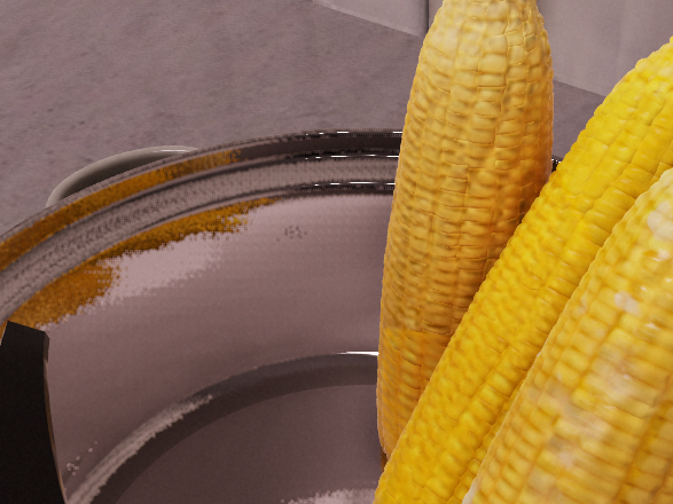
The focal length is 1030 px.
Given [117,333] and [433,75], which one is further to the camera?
[117,333]

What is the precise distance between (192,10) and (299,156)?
490 mm

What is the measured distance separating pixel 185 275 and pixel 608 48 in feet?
1.245

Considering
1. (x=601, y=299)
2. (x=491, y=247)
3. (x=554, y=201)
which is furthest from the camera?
(x=491, y=247)

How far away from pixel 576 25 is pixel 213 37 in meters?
0.273

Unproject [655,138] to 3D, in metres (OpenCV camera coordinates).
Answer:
(0.079, -0.028, 0.257)

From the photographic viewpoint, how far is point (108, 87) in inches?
28.65

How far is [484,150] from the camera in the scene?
27.7cm

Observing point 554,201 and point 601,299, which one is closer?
point 601,299

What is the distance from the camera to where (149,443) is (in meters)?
0.377

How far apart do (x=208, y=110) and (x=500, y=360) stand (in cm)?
45.1

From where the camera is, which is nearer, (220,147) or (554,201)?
(554,201)

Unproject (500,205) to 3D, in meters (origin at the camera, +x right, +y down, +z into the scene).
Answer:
(0.045, -0.013, 0.286)

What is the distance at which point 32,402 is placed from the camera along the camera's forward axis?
14.9 cm

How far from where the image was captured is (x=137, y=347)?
36.6 centimetres

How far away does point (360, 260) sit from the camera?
0.377 metres

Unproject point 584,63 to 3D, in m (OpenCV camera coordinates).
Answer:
(0.158, -0.120, 0.661)

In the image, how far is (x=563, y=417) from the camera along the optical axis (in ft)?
0.751

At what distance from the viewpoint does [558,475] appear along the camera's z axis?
0.747ft

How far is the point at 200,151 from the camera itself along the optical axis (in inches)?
14.32

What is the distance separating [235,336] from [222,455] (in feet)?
0.150

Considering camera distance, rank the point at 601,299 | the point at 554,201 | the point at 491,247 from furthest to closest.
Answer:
1. the point at 491,247
2. the point at 554,201
3. the point at 601,299

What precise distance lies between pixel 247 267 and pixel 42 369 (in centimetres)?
21.8
